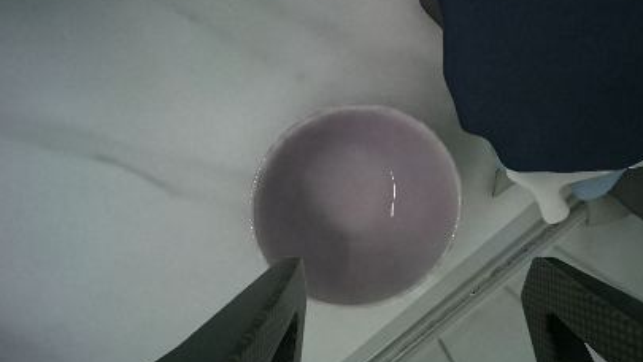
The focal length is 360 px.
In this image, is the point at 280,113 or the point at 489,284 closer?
the point at 280,113

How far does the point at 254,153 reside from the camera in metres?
0.23

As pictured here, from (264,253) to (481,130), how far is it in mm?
123

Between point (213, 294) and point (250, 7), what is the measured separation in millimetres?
182

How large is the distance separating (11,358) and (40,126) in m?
0.16

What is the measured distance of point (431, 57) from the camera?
8.80 inches

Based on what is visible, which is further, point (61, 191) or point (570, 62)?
point (61, 191)

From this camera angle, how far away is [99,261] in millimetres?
243

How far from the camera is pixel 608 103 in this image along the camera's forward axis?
0.483 ft

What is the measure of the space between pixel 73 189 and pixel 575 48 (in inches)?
10.75

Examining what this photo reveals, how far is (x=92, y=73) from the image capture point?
218 mm

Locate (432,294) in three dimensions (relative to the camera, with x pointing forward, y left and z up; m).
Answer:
(0.265, -0.090, -0.090)

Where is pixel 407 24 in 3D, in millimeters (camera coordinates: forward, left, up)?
(219, -54, 93)

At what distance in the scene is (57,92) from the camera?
8.64 inches

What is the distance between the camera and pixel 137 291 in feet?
0.82

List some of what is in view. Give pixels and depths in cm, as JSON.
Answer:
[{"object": "pale purple bowl", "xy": [389, 232], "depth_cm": 23.6}]

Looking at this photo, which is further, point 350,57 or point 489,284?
point 489,284

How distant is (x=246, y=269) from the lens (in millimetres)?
251
